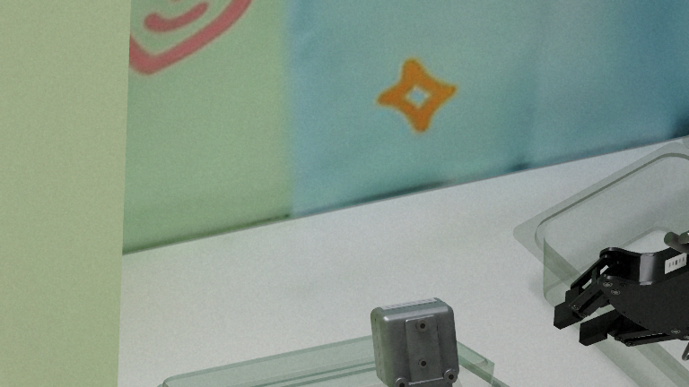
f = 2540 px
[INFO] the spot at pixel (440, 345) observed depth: 1.41m
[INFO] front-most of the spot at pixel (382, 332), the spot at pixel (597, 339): the spot at pixel (382, 332)
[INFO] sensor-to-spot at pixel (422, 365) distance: 1.40m
